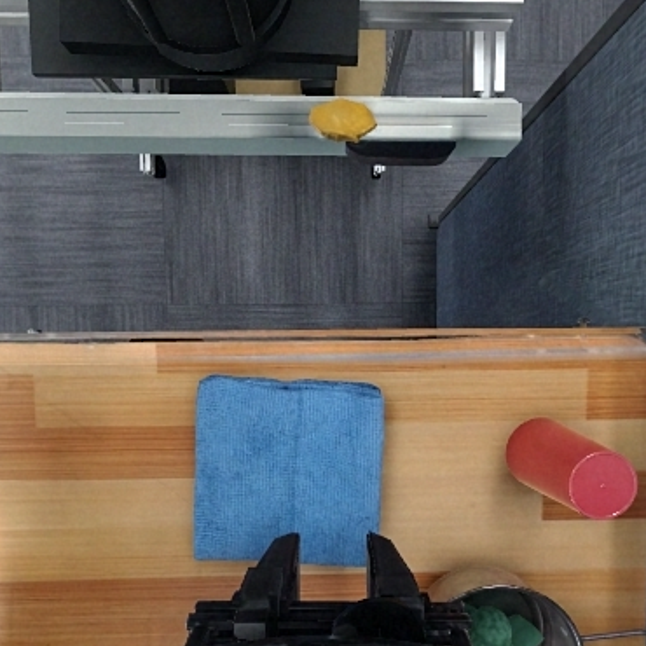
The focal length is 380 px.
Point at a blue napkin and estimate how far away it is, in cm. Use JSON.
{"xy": [285, 474], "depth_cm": 21.6}
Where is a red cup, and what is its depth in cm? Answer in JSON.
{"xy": [575, 463], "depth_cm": 17.5}
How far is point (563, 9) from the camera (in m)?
0.793
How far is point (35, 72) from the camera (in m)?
0.203
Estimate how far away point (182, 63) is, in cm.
20.0
